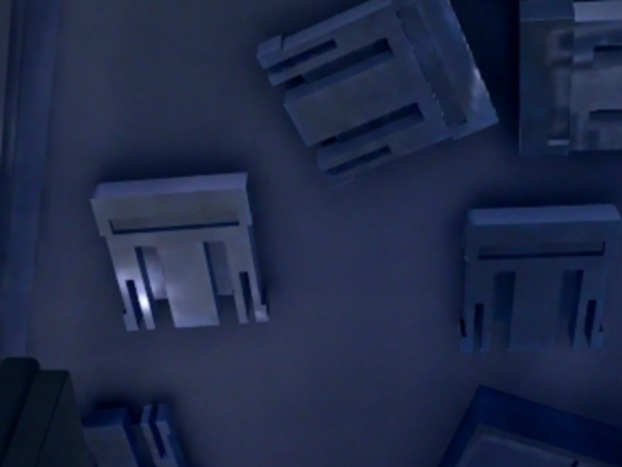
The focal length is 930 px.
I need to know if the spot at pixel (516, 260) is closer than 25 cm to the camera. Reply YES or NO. YES.
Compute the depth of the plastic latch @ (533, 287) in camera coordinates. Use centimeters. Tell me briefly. Its depth is about 11.6 cm.
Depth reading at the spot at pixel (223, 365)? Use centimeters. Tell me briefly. Somewhere near 13.1 cm.
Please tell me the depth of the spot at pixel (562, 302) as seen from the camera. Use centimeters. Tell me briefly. The depth is 12.1 cm.
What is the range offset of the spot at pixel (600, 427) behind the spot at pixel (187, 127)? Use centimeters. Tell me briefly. The spot at pixel (600, 427) sits 2.1 cm further back.
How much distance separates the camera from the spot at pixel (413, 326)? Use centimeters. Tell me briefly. 12.6 cm from the camera.
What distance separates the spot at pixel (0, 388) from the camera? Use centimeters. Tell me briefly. Looks like 9.1 cm.
